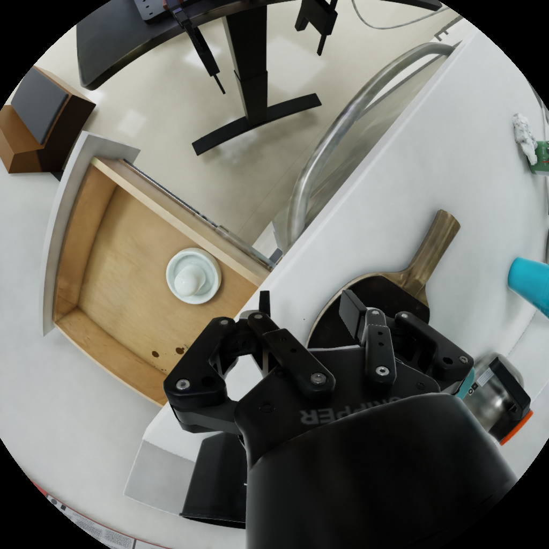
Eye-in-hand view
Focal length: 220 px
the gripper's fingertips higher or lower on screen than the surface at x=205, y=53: lower
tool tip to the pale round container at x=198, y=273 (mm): 237
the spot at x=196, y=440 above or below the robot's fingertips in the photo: below
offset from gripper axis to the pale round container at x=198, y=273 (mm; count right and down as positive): (-144, 39)
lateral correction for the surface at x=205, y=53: left
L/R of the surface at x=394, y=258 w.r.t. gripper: right
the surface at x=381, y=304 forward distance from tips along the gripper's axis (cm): 3.6
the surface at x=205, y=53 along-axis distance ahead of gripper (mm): 114
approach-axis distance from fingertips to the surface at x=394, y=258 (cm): 4.9
